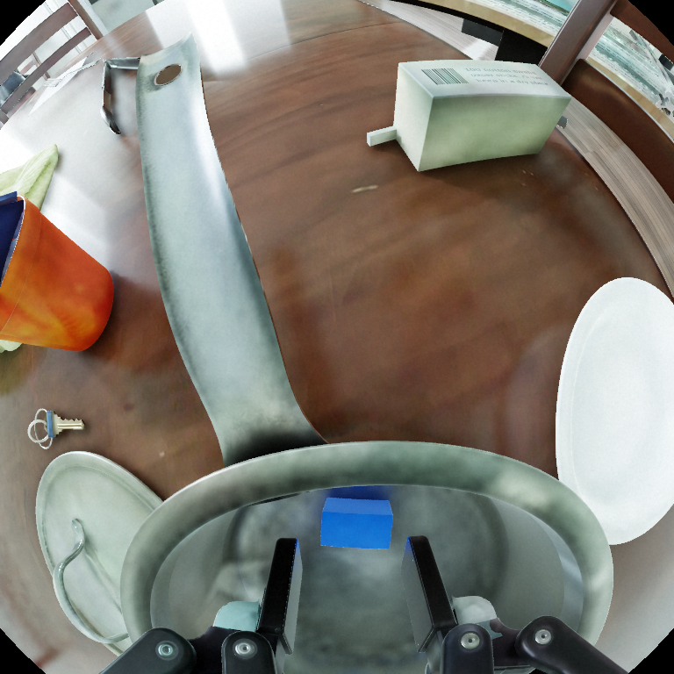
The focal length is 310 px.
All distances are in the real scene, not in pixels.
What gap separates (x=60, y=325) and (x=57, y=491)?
129 millimetres

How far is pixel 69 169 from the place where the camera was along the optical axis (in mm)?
200

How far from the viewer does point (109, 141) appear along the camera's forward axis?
0.20 m

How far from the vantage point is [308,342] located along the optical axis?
144 millimetres

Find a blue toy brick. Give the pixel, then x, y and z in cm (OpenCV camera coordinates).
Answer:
(335, 529), at (-0.1, 7.6, 10.5)

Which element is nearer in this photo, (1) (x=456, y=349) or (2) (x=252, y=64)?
(1) (x=456, y=349)

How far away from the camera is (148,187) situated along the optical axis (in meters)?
0.07

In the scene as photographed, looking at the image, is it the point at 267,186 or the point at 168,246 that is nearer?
the point at 168,246

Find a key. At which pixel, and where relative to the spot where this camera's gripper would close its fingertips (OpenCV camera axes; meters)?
(52, 429), offset (-0.203, -0.010, 0.052)

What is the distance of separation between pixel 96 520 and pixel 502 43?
73.4 centimetres

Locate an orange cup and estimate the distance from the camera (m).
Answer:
(53, 298), 0.107 m

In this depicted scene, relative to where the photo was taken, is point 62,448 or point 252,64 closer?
point 62,448

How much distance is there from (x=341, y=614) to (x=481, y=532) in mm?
83

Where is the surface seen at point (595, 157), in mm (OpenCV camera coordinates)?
(1345, -934, 994)

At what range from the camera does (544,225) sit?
0.15m

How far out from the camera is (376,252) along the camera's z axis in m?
0.15

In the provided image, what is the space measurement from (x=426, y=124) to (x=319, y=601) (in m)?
0.24

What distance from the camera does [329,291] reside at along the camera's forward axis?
148mm

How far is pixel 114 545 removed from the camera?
0.394 feet

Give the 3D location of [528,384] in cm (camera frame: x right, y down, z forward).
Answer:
(9.6, 2.4, 13.2)
